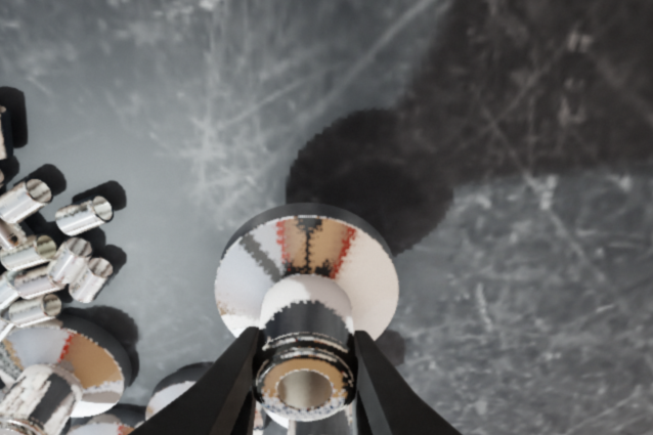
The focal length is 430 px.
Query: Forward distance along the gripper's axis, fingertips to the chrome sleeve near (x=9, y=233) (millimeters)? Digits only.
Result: 50
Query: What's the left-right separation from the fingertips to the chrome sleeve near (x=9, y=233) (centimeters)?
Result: 10.9 left
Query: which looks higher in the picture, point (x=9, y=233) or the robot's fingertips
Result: point (x=9, y=233)
